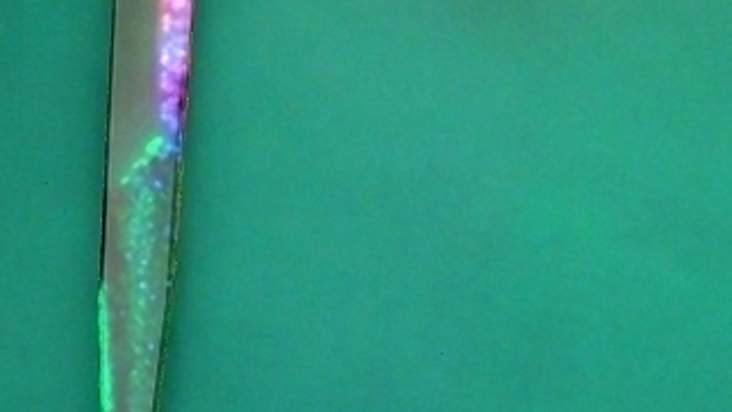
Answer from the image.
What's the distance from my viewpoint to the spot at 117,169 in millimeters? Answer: 274 millimetres
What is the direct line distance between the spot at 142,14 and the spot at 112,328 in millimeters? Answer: 48 millimetres
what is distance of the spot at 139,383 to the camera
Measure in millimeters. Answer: 269 millimetres
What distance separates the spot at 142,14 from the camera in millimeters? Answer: 278 millimetres
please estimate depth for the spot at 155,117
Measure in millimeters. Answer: 275 millimetres
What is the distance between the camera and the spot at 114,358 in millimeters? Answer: 270 millimetres
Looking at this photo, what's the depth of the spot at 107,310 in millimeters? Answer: 271 millimetres
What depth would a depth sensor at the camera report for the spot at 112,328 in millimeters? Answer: 270 millimetres
